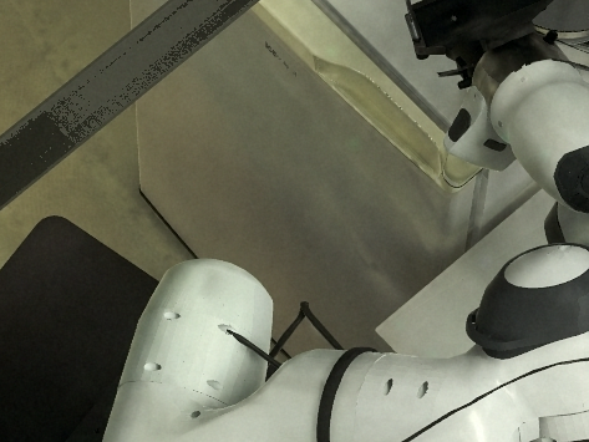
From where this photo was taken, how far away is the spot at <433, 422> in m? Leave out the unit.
2.73

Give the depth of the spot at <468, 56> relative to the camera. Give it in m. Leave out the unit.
3.22

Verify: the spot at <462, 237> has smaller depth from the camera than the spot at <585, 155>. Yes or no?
no

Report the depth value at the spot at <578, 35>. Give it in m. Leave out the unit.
3.38

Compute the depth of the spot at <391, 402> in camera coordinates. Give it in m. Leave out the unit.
2.79

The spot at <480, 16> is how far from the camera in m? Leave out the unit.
3.16

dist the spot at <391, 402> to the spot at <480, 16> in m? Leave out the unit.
0.49

